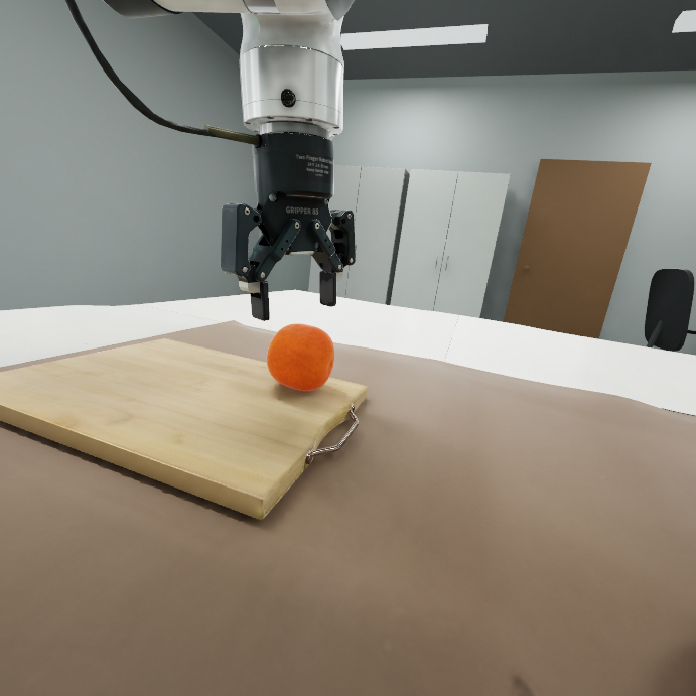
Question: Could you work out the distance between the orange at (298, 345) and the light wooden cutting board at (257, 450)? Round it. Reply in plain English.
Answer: Somewhere around 12 centimetres.

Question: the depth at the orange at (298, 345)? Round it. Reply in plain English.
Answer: Roughly 36 centimetres from the viewpoint.

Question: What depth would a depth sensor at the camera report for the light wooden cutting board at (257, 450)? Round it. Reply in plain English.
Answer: I'd say 27 centimetres.

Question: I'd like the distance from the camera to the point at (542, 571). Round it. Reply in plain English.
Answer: That's 22 centimetres.

